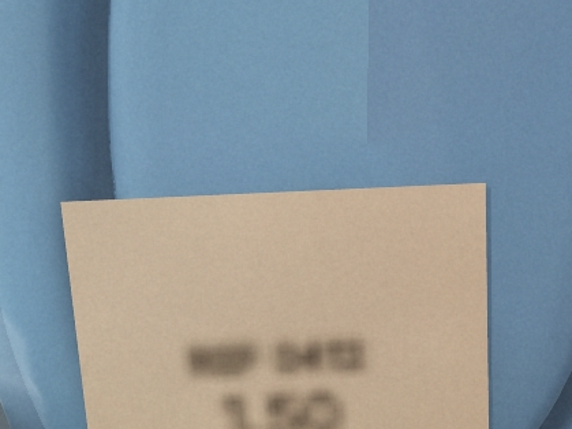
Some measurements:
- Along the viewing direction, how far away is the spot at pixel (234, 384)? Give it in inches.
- 4.3 in
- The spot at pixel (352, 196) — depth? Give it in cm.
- 10.3 cm
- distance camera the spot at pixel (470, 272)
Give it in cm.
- 10.4 cm
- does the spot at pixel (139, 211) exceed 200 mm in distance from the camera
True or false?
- false
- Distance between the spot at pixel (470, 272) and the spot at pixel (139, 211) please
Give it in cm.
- 3.5 cm
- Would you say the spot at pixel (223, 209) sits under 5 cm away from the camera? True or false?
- false
